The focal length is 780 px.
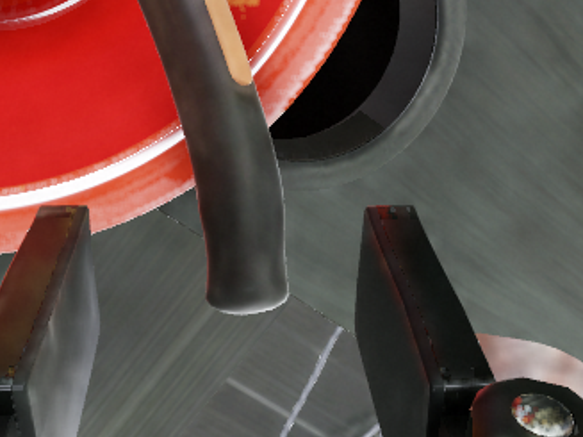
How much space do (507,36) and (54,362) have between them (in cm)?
17.6

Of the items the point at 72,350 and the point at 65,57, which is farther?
the point at 65,57

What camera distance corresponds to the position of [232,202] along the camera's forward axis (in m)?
0.137

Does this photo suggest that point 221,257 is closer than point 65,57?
Yes

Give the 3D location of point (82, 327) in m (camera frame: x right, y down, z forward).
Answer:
(-0.027, 0.014, 0.099)

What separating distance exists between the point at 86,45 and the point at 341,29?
0.213ft

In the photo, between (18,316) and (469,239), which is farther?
(469,239)

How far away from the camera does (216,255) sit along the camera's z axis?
138 mm

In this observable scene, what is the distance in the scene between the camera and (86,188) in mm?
156

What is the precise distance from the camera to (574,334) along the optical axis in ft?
0.875

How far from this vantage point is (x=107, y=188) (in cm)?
15.7

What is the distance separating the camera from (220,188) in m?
0.139

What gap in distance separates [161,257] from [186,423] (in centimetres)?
26.4

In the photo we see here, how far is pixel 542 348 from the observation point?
0.086 m

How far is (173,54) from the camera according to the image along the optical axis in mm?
144

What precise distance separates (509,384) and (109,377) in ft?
3.409

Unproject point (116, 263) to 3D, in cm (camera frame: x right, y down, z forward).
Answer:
(-22.7, 5.8, 99.6)

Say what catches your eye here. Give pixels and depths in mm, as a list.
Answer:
- pliers (220, 134): 141 mm
